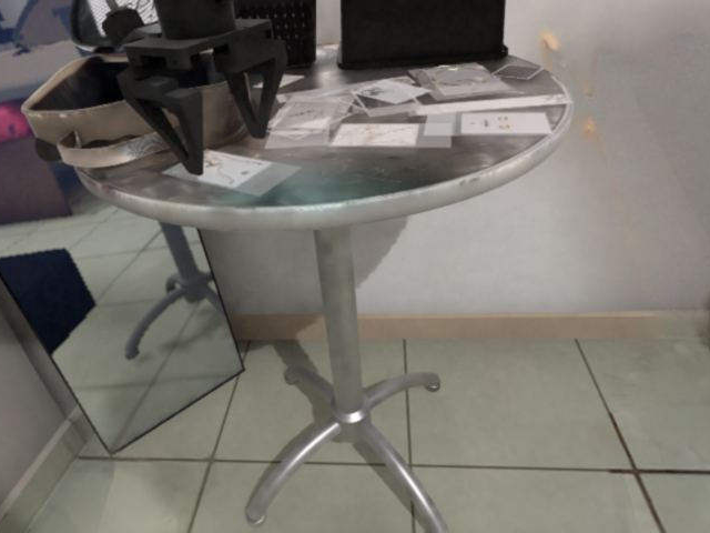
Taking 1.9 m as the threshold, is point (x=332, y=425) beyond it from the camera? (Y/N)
N
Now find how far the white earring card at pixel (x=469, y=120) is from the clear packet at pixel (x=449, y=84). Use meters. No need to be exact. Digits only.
0.11
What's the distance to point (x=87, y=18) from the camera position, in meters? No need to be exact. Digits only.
0.60
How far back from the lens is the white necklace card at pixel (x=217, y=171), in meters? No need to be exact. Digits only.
0.43
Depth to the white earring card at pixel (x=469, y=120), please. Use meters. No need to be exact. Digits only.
0.50
